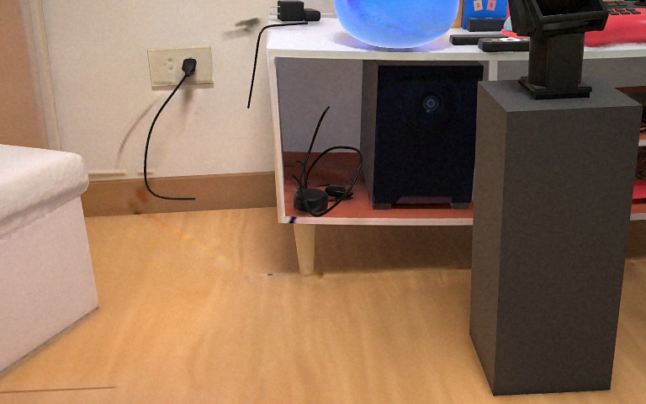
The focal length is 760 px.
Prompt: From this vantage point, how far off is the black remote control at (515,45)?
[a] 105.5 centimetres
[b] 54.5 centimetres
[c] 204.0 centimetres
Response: a

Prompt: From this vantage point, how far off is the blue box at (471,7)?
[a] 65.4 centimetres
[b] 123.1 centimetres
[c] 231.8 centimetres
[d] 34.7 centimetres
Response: b

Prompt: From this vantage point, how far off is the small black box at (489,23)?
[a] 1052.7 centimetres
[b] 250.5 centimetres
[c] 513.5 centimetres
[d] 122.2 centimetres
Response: d

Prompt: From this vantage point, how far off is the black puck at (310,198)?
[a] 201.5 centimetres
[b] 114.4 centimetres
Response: b

